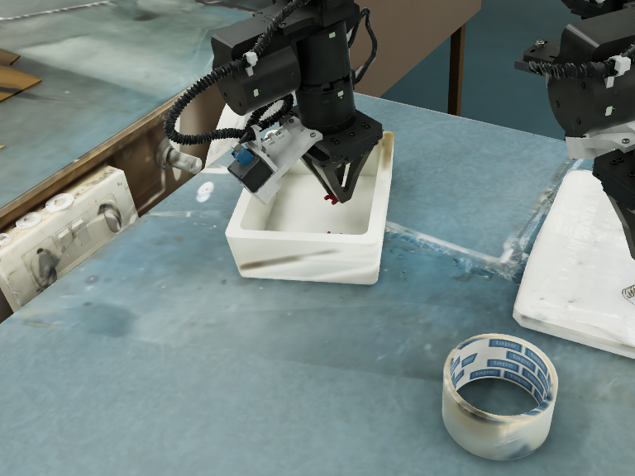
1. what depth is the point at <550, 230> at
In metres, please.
I'd say 0.699 m.
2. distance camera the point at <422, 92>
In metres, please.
About 2.532 m from the camera.
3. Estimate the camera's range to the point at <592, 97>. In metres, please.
0.433 m or so.
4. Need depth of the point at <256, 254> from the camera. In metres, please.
Estimated at 0.682 m.
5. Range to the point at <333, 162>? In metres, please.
0.657 m or so.
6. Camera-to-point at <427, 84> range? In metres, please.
That's 2.573 m.
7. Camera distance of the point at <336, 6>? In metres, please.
About 0.581 m from the camera.
